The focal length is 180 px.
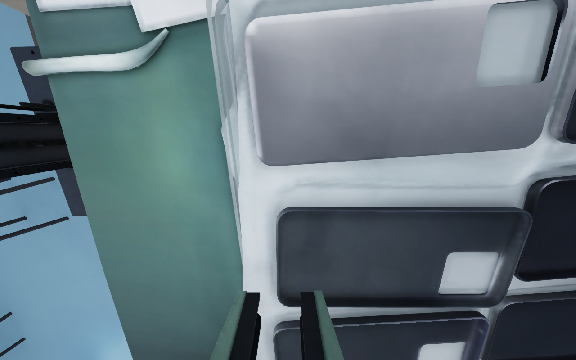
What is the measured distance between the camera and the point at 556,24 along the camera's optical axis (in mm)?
98

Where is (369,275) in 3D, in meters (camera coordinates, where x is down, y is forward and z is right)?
(0.072, 0.136, 0.061)

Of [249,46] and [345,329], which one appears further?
[345,329]

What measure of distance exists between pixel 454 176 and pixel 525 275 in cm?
11.2

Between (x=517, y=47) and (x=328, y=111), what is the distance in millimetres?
112

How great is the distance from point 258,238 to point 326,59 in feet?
0.387

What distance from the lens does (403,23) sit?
93 mm

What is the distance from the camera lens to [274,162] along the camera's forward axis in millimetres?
112

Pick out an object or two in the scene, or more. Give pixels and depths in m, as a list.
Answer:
- dark grey phone case (364, 271): 0.136 m
- phone cases (405, 74): 0.099 m

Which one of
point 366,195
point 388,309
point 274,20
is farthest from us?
point 388,309

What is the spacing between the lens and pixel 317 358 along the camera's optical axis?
7.1cm

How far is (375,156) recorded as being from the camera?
111mm

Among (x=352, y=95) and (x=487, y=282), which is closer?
(x=352, y=95)

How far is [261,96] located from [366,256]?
5.11 inches

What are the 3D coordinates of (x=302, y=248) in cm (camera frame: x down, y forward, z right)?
(4.9, 13.1, 1.1)

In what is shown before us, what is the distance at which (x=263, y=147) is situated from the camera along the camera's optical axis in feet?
0.361

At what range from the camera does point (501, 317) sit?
0.158 m

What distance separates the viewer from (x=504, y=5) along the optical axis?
97 millimetres
